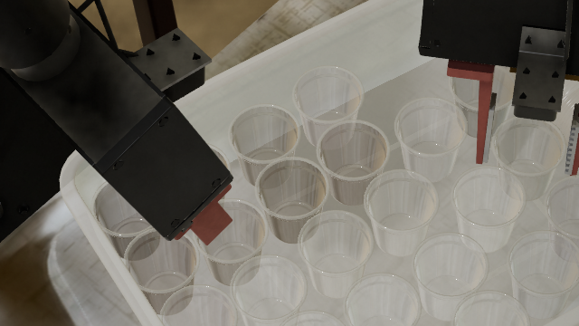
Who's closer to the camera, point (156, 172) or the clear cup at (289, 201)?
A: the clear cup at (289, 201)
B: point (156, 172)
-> B
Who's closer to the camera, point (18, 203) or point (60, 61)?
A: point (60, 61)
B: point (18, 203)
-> A
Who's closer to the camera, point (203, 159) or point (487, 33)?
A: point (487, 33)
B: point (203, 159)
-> B
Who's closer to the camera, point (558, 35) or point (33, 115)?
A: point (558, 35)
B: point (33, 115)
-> A
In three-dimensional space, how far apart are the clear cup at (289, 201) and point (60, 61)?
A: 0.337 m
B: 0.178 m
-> A
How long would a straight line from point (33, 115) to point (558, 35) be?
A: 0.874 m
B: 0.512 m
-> A
